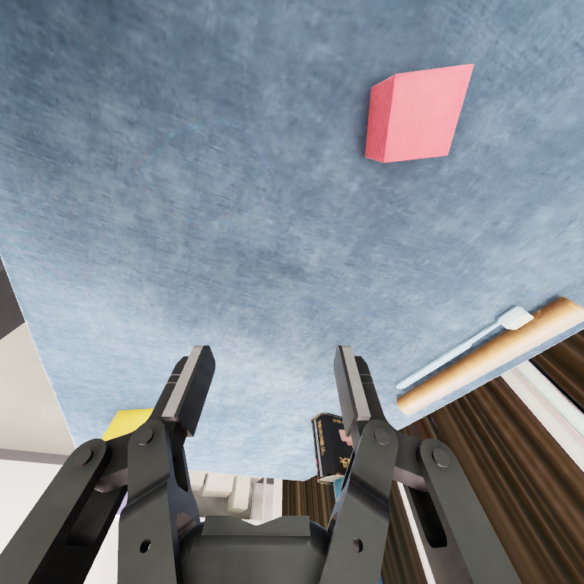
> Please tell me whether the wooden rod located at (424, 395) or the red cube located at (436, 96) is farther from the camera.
The wooden rod
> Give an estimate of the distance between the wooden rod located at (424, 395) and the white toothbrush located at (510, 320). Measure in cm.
15 centimeters
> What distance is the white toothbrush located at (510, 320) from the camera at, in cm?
22 centimeters
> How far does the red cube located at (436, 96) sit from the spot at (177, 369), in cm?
18 centimeters
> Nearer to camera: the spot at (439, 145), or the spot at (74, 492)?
The spot at (74, 492)
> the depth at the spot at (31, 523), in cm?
6 centimeters
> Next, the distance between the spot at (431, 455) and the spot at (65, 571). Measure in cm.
12 centimeters
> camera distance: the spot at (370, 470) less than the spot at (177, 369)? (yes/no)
Yes
